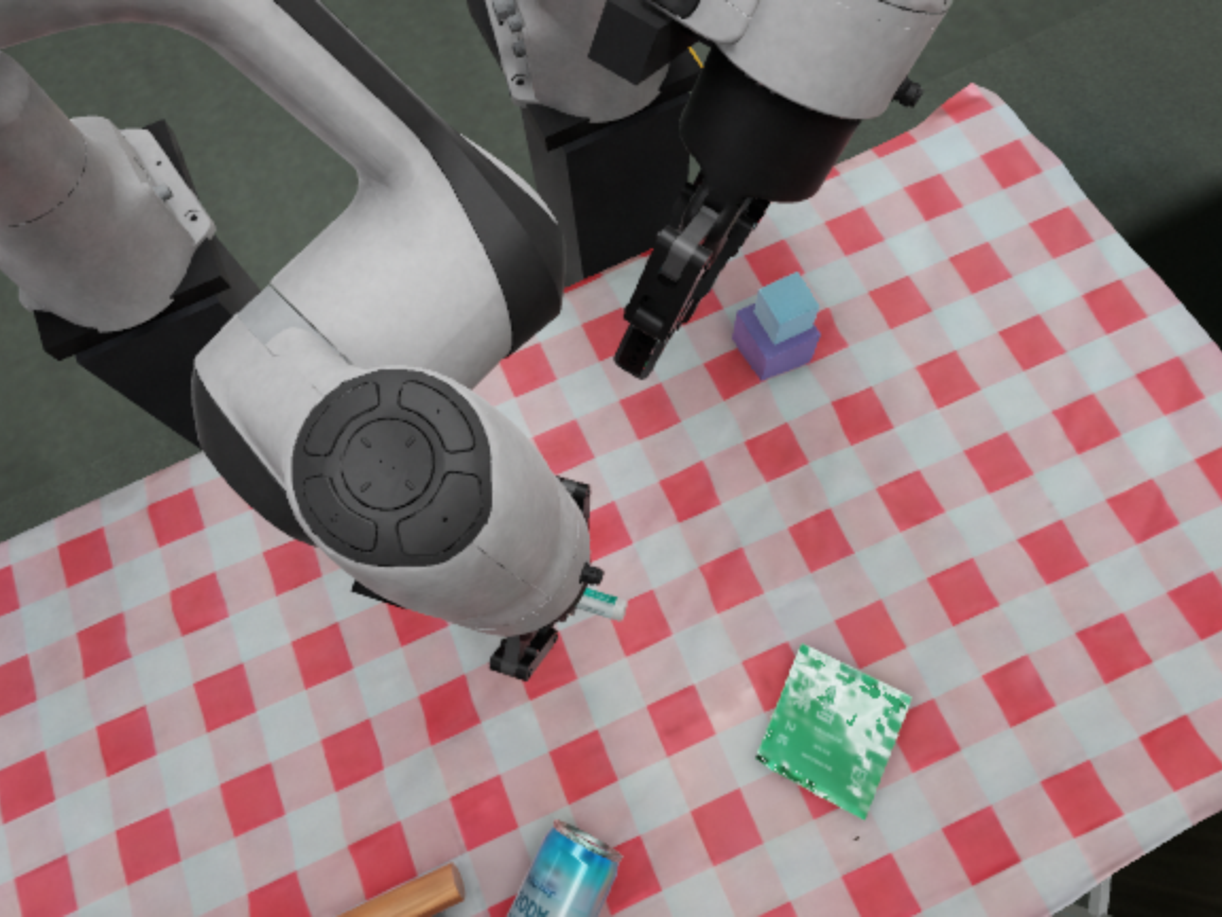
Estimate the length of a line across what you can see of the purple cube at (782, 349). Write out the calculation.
Physical span ≈ 6.9 cm
Edge pixels: (732, 333), (810, 358)
Span in pixels = √((810 − 732)² + (358 − 333)²) = 82 px
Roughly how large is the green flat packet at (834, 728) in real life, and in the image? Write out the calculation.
Physical span ≈ 9.3 cm
Edge pixels: (810, 789), (857, 671)
Span in pixels = √((857 − 810)² + (789 − 671)²) = 127 px
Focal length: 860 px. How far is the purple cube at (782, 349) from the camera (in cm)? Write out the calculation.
Depth = focal length × physical span ÷ span in pixels = 860 × 6.9 ÷ 82 = 72.4 cm
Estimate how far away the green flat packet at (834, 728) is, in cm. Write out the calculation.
Depth = focal length × physical span ÷ span in pixels = 860 × 9.3 ÷ 127 = 63.0 cm
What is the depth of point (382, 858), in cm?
64.0
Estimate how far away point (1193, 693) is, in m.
0.642
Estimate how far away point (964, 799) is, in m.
0.627
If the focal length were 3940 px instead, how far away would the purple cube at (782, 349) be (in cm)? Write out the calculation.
Depth = focal length × physical span ÷ span in pixels = 3940 × 6.9 ÷ 82 = 331.5 cm
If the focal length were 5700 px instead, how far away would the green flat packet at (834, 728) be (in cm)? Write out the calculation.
Depth = focal length × physical span ÷ span in pixels = 5700 × 9.3 ÷ 127 = 417.4 cm
